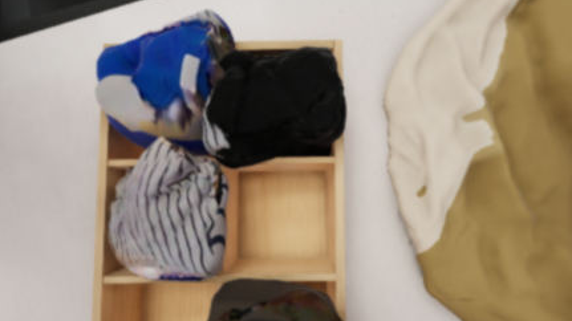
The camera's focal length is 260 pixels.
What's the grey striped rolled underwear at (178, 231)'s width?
2.9 inches

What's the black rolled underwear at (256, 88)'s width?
3.2 inches

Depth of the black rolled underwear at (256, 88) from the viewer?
6.1 inches

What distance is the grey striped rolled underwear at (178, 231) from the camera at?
6.1 inches

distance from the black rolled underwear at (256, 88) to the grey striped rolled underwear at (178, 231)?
3.8 inches

